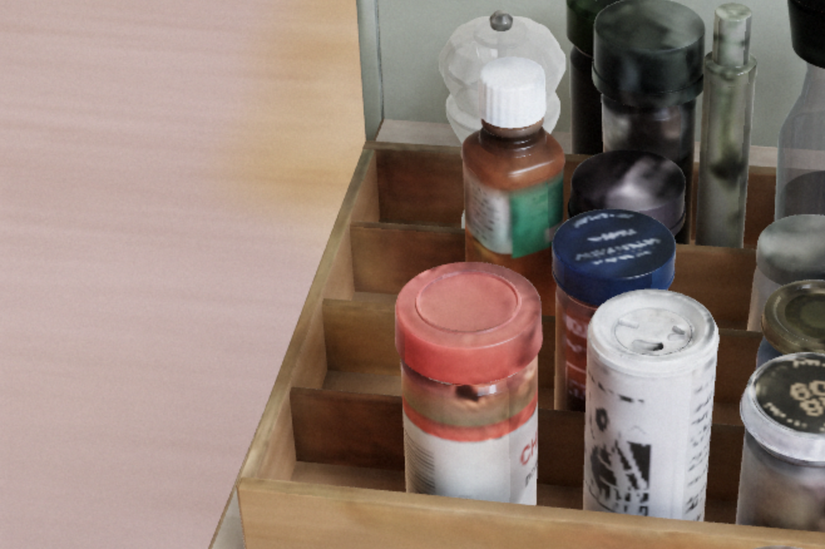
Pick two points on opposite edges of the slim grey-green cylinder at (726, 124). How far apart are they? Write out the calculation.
Physical span ~ 2.3 cm
Edge pixels: (700, 123), (752, 126)
Span in pixels = sqrt((752 - 700)**2 + (126 - 123)**2) = 52 px
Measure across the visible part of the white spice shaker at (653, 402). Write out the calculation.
Physical span ~ 4.8 cm
Edge pixels: (585, 397), (711, 408)
Span in pixels = sqrt((711 - 585)**2 + (408 - 397)**2) = 126 px
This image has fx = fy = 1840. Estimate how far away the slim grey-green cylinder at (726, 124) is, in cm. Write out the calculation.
Distance from the camera = focal length * physical span / span in pixels = 1840 * 2.3 / 52 = 81.4 cm
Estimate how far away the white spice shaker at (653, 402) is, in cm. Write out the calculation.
Distance from the camera = focal length * physical span / span in pixels = 1840 * 4.8 / 126 = 70.1 cm
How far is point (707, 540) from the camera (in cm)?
70.5
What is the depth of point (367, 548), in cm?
73.7
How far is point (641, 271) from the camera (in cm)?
73.2
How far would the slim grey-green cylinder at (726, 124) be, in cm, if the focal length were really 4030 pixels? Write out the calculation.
Distance from the camera = focal length * physical span / span in pixels = 4030 * 2.3 / 52 = 178.2 cm
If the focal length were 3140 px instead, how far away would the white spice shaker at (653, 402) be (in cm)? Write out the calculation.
Distance from the camera = focal length * physical span / span in pixels = 3140 * 4.8 / 126 = 119.6 cm
